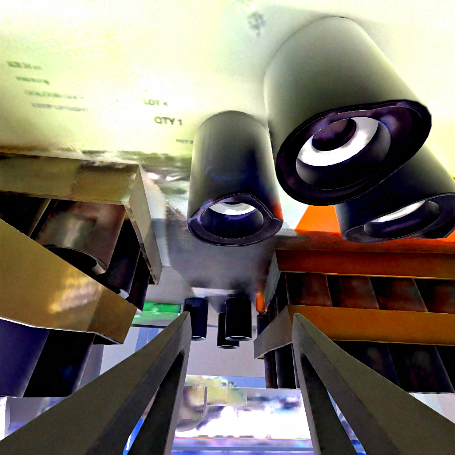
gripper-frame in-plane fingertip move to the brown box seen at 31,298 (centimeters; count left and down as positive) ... +18.3, +5.3
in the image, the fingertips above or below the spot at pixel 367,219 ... below
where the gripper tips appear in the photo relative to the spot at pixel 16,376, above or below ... above
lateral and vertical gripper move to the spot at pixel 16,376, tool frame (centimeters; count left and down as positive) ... +19.7, +11.8
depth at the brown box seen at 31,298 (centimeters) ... 21.0
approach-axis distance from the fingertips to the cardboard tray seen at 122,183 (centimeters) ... 19.8
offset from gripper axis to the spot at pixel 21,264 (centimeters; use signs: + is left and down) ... +18.7, +2.2
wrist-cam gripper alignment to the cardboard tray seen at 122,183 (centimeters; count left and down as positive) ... +14.4, -2.6
